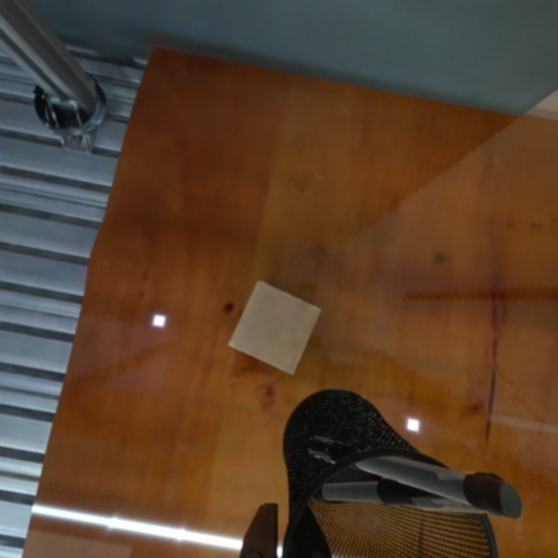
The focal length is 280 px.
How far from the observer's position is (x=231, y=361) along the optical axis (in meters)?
0.290

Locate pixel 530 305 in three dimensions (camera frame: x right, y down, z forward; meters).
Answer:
(0.271, 0.029, 0.303)

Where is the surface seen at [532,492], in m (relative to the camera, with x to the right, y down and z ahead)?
(0.260, 0.219, 0.290)

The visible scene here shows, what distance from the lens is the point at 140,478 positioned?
28.0cm

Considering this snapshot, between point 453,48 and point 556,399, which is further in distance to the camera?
point 556,399

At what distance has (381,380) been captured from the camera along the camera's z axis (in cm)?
29.3

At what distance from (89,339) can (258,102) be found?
0.309 metres

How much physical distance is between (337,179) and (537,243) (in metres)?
0.230

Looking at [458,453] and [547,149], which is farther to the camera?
[547,149]

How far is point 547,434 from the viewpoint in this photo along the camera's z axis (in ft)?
0.966

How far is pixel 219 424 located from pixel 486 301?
1.013ft

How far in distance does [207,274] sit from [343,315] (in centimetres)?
14.9

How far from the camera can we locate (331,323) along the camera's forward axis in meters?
0.296

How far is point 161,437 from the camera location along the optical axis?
0.283 metres

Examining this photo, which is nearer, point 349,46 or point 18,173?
point 349,46

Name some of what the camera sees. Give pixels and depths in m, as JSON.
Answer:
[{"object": "light wooden block", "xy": [272, 341], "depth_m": 0.230}, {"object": "black pen holder", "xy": [302, 479], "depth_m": 0.137}]

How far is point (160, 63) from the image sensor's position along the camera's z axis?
31.1 cm

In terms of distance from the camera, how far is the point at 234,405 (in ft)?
0.943
